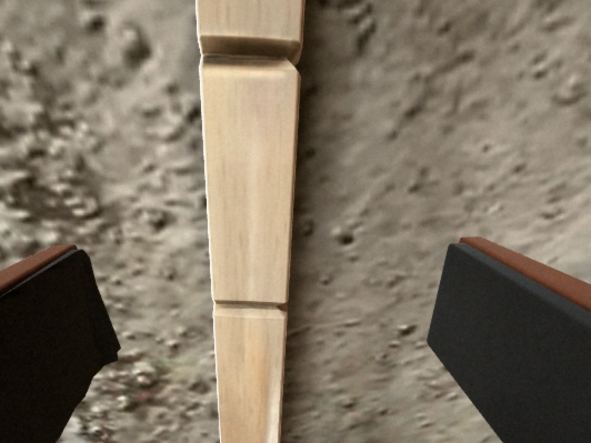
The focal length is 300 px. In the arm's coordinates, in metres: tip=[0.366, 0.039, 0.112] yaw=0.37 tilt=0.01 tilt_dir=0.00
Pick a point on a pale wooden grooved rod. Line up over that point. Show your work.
Pale wooden grooved rod: pixel (254, 47)
Where the gripper would land: (270, 252)
Offset right in the picture: about -0.004 m
Offset up in the picture: about 0.052 m
Picture right, in the arm's axes = (cos(yaw), sin(yaw)) = (cos(0.37), sin(0.37)) = (0.932, 0.362)
Picture up, in the arm's axes = (-sin(yaw), cos(yaw)) = (-0.362, 0.932)
Move = offset right * picture right + offset up * picture up = -0.004 * (0.932, 0.362) + 0.052 * (-0.362, 0.932) = (-0.023, 0.047) m
Target = tip + move = (0.366, 0.039) + (-0.023, 0.047) = (0.343, 0.086) m
Length of the move = sqrt((-0.023)^2 + 0.047^2) = 0.052 m
Lined up already (within 0.02 m)? 0.052 >= 0.02, so no
